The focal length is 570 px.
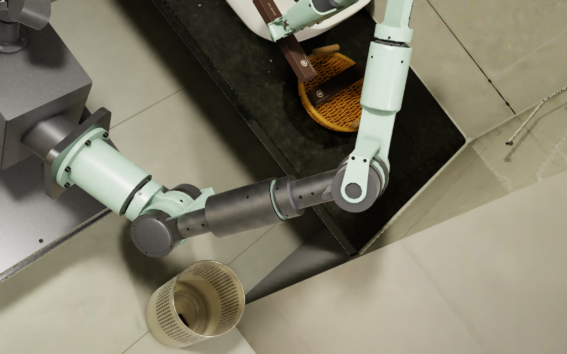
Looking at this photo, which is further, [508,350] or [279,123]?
[279,123]

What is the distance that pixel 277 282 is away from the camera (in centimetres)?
166.4

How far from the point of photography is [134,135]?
192.9 centimetres

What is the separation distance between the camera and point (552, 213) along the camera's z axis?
0.83m

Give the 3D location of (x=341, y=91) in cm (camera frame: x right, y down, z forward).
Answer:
(14.0, -20.5, 136.7)

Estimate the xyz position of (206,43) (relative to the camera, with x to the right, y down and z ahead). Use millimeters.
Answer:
(-168, -293, 1248)

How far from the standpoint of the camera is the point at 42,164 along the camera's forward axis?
1.39 meters

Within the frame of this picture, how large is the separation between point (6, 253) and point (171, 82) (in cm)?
96.5

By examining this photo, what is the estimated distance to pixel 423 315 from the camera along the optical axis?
1.16 m

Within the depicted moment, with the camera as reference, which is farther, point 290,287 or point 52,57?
point 290,287

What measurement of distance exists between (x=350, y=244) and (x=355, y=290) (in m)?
0.12

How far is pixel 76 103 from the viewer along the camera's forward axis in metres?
1.05

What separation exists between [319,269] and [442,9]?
700 mm

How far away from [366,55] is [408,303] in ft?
2.12

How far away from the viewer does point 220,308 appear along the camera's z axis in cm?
172.6

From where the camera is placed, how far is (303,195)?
866mm

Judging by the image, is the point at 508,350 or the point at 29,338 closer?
the point at 508,350
